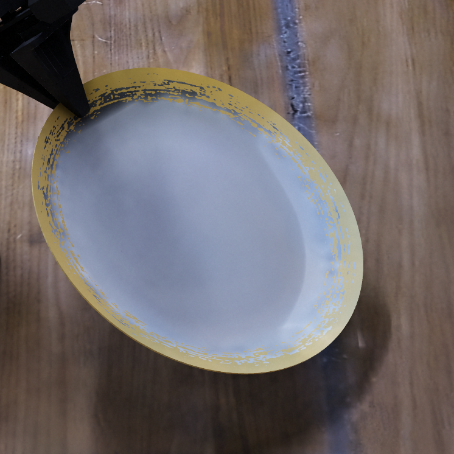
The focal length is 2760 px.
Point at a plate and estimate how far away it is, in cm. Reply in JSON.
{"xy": [218, 230], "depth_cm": 197.8}
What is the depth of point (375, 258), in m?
2.08
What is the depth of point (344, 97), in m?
2.25
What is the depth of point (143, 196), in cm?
196.9
